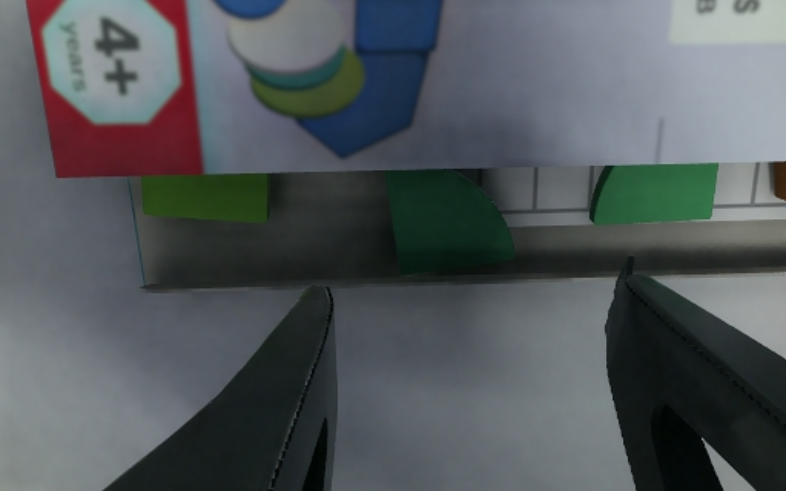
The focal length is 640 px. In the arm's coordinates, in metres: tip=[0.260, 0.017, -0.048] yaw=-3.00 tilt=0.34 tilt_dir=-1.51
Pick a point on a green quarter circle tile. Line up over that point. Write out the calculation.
Green quarter circle tile: pixel (422, 201)
Where the gripper would land: (444, 236)
Error right in the image: about -0.005 m
Error up in the image: about 0.008 m
Image right, in the arm's axes = (cos(yaw), sin(yaw)) = (cos(-3.00), sin(-3.00)) = (-0.990, -0.141)
Image up, in the arm's axes = (-sin(yaw), cos(yaw)) = (0.141, -0.990)
Move = error right * image right + error up * image up = -0.005 * (-0.990, -0.141) + 0.008 * (0.141, -0.990) = (0.006, -0.007) m
New position = tip + move = (0.260, 0.017) + (0.006, -0.007) = (0.266, 0.010) m
Length of the move = sqrt(0.006^2 + (-0.007)^2) = 0.009 m
Lined up already (within 0.02 m)? 0.009 < 0.02, so yes
